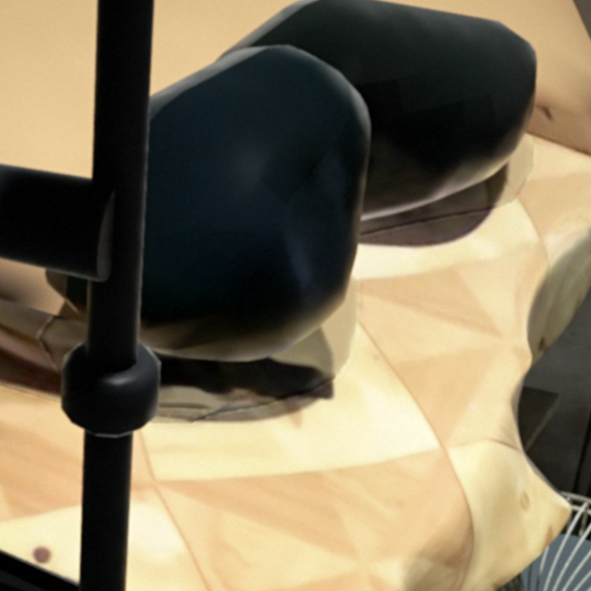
The camera sees the black folding stand seen at (110, 395) at a depth of 868 millimeters.
Looking through the camera, point (51, 332) is about 1334 millimeters away.
Point (350, 256) lies at roughly 1273 millimeters from the camera.
Measured point to point, point (51, 332) and the black folding stand seen at (110, 395) are 473 millimeters apart.
The distance from the camera to point (316, 232) is 1243 millimeters.
In this image, the depth of point (406, 47) is roughly 1438 millimeters.
In this image, the depth of point (87, 480) is roughly 910 millimeters.
